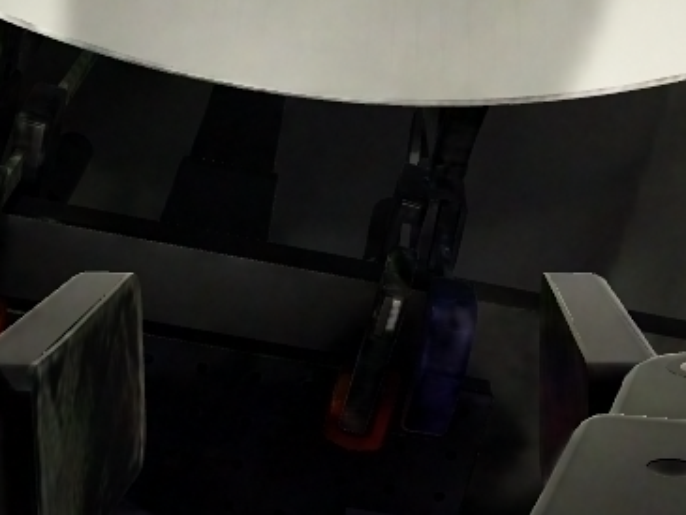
To grasp the point at [609, 70], the jaws have to slide right.
In image space, the end effector points at the point at [609, 70] after moving up.
Measured along the approach axis, the fingertips are short of the point at [609, 70] by 38 cm.
